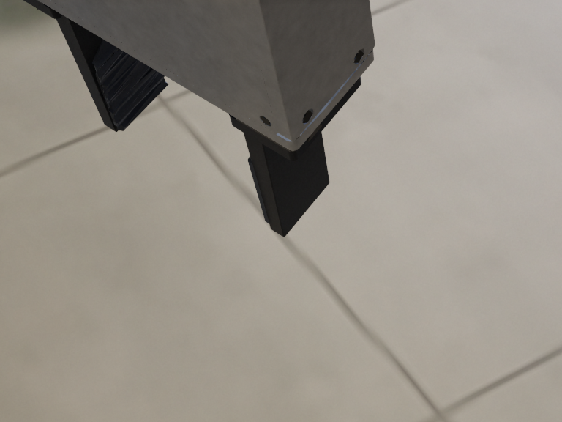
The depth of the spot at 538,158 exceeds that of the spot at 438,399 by 0.6 ft.
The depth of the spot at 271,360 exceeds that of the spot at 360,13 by 2.5 ft.
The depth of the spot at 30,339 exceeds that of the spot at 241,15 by 2.7 ft.
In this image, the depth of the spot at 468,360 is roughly 4.0 ft.
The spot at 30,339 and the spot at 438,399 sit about 1.1 ft from each other.
